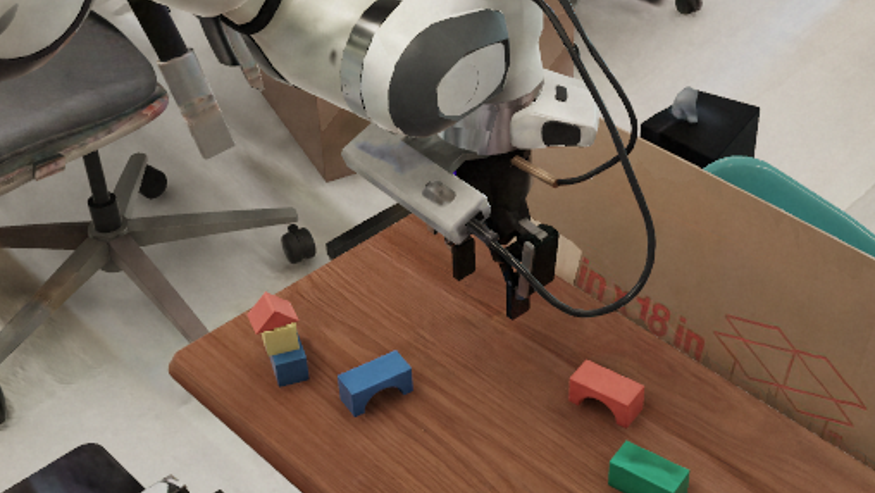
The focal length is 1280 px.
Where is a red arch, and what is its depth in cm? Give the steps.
Position in the image: (620, 404)
Endpoints: (570, 376), (640, 410)
Span in the image = sqrt((640 - 570)^2 + (410 - 376)^2) = 78 px
Actual span: about 6.8 cm
Distance from the camera = focal length * actual span / span in the image = 1280 * 6.8 / 78 = 111.6 cm
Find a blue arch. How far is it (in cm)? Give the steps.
Position in the image: (378, 374)
Endpoints: (341, 398), (411, 367)
Span in the image = sqrt((411 - 341)^2 + (398 - 367)^2) = 77 px
Actual span: about 6.8 cm
Distance from the camera = focal length * actual span / span in the image = 1280 * 6.8 / 77 = 113.0 cm
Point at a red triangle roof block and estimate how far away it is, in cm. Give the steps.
Position in the image: (267, 309)
Endpoints: (248, 317), (290, 303)
Span in the image = sqrt((290 - 248)^2 + (317 - 303)^2) = 44 px
Actual span: about 4.0 cm
Distance from the camera = focal length * actual span / span in the image = 1280 * 4.0 / 44 = 116.4 cm
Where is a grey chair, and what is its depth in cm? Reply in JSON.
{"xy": [55, 128], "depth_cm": 184.8}
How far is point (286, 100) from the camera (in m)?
2.780
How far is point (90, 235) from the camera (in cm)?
227.6
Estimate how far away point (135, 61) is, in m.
1.985
